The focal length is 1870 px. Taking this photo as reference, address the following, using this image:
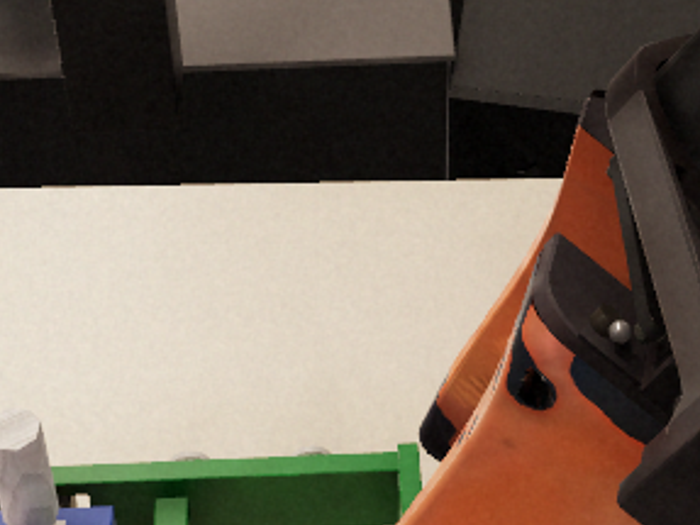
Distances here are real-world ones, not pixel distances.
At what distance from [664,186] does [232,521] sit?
0.721 ft

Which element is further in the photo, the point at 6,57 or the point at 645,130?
the point at 6,57

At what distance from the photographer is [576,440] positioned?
26.9 cm

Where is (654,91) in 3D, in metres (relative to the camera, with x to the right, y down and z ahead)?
(0.046, -0.026, 0.285)

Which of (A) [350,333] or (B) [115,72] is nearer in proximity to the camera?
(A) [350,333]

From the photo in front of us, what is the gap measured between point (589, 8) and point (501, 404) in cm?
49.9

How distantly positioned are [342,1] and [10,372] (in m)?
0.32

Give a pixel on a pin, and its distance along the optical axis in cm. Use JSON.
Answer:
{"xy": [32, 470], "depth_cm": 40.6}

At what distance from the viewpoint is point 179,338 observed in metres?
0.56

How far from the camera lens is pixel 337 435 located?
533mm

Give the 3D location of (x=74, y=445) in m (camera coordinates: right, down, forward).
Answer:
(-0.079, 0.053, 0.533)

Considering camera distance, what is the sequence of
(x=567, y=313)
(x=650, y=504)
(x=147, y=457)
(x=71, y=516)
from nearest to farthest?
(x=650, y=504) → (x=567, y=313) → (x=71, y=516) → (x=147, y=457)

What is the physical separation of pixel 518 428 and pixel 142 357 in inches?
11.64

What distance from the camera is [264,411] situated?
540 millimetres

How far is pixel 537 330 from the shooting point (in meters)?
0.26

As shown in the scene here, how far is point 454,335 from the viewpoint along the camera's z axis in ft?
1.84

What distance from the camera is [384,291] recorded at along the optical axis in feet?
1.88

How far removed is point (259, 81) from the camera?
31.65 inches
